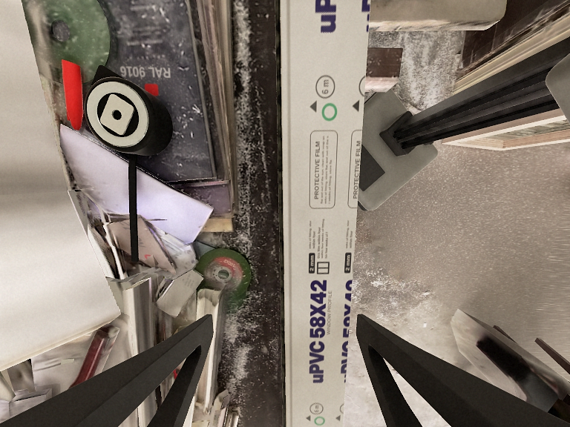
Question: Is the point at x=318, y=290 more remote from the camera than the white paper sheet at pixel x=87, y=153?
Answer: no

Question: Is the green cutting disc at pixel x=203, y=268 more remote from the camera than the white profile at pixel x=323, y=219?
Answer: yes

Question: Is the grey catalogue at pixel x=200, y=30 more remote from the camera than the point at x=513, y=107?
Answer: no

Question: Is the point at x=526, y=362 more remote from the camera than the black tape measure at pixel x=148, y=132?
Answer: yes

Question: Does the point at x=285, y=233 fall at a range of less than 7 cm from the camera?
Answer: no

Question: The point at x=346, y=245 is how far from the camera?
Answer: roughly 13.8 cm

